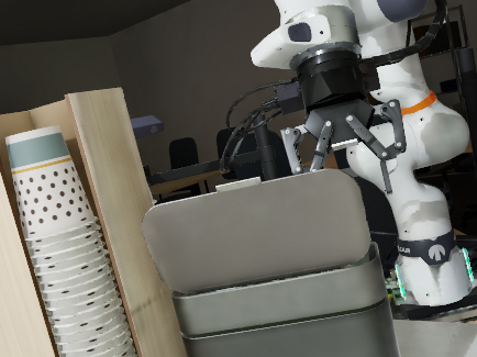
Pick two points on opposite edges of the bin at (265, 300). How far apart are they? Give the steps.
True size ≈ 23.5 cm
Edges: (183, 346), (388, 302)
Size in the image = √((388 - 183)² + (346 - 302)²) = 210 px
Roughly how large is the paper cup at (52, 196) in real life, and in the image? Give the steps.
True size ≈ 11.5 cm
Edges: (36, 129), (62, 233)
Size in the image = √((62 - 36)² + (233 - 129)²) = 107 px
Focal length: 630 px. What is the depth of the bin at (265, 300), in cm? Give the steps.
Distance from the camera = focal length · true size / size in the image = 630 · 23.5 / 210 = 70.5 cm
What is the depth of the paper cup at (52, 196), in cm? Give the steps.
Distance from the camera = focal length · true size / size in the image = 630 · 11.5 / 107 = 67.7 cm
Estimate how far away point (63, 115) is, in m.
0.747
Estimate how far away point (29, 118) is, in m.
0.767
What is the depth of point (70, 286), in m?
0.687
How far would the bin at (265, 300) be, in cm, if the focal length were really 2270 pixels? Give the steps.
Distance from the camera = focal length · true size / size in the image = 2270 · 23.5 / 210 = 254.0 cm
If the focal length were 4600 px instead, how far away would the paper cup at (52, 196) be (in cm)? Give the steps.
Distance from the camera = focal length · true size / size in the image = 4600 · 11.5 / 107 = 494.4 cm
